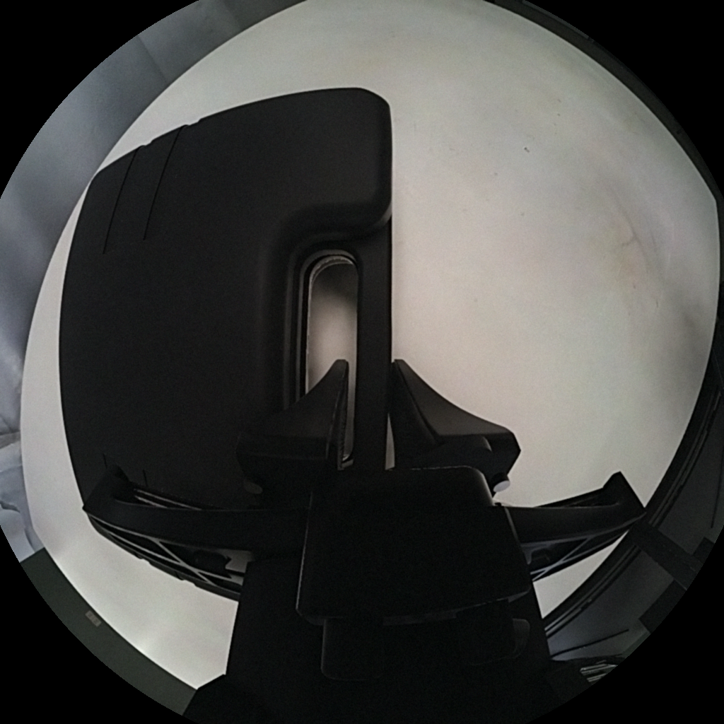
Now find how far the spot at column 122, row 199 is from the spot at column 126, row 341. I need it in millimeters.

about 87 millimeters

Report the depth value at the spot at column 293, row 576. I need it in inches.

about 1.0 inches

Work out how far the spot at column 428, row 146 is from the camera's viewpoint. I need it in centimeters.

about 13.5 centimeters

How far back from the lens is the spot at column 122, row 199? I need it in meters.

about 0.092 meters

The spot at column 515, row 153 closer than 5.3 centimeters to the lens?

no

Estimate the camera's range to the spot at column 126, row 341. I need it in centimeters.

about 9.3 centimeters

